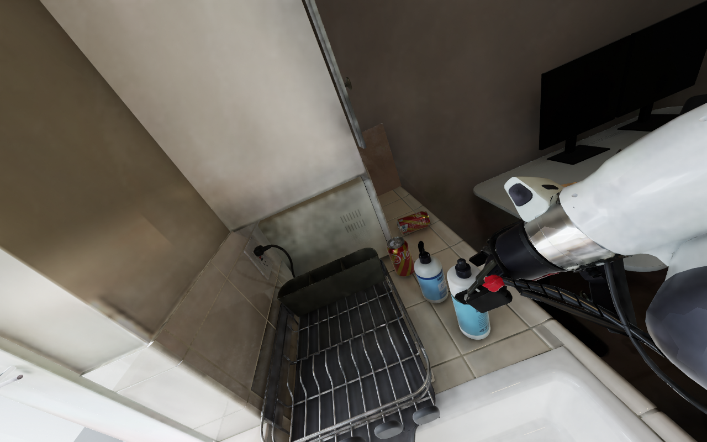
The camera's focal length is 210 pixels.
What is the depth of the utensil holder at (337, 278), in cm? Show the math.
Actual size ≈ 29.3 cm
Edges: (282, 303), (379, 261)
Size in the image = √((379 - 282)² + (303 - 261)²) = 106 px
Distance = focal length × actual size / size in the image = 210 × 29.3 / 106 = 58.0 cm
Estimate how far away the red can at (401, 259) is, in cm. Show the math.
Actual size ≈ 12.7 cm
Edges: (394, 237), (407, 276)
Size in the image = √((407 - 394)² + (276 - 237)²) = 41 px
Distance = focal length × actual size / size in the image = 210 × 12.7 / 41 = 65.0 cm
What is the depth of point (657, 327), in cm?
14.7
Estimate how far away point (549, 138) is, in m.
1.121
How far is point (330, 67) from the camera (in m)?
0.539
